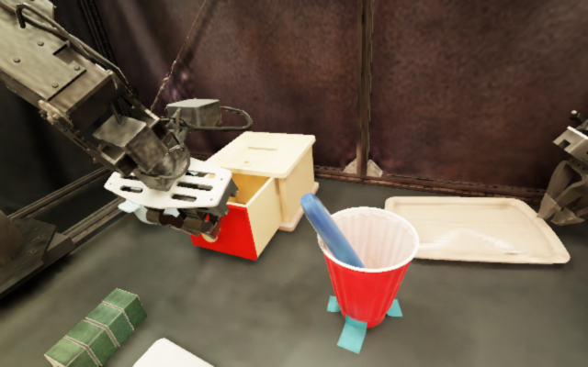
Tell me how far into the scene the green sushi slice at x=119, y=323 sits, measured from the camera. I need it in inches. Tell me briefly.
Maybe 13.6in.
Estimate the distance from the camera to the wooden box at x=249, y=159. I need it in inches. Answer in a sentence.
Its depth is about 19.6in.
Please determine how far apart the wooden box at x=249, y=159 and the tray at x=456, y=216 are. I need it in inches. Tell me briefly.
Roughly 13.5in in a straight line.
The red container at x=368, y=227 farther than the blue utensil at x=315, y=209 by (inches)? Tell me briefly.
Close to 2.6in.
Camera-to-tray at x=456, y=216 range (inches)? Answer in a sentence.
That's 19.3in.
In this picture, how far from the camera is the point at x=105, y=354 (inches)? Tell me briefly.
Looks like 13.1in.
